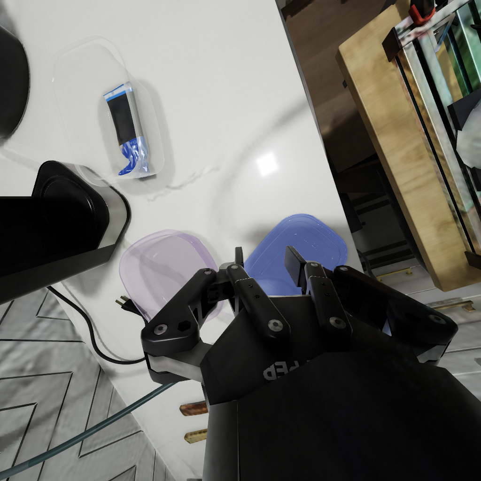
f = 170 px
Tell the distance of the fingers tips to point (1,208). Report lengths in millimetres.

398 mm.

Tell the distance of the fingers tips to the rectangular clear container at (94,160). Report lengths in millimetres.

279 mm.

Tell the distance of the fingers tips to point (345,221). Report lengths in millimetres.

155 mm.

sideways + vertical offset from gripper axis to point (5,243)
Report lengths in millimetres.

Left 354 mm, down 18 mm.

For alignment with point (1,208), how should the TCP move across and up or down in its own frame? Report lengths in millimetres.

Left 378 mm, up 26 mm.

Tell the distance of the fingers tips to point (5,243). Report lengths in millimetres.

366 mm.

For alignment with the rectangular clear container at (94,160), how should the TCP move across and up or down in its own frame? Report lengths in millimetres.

Left 228 mm, up 93 mm.

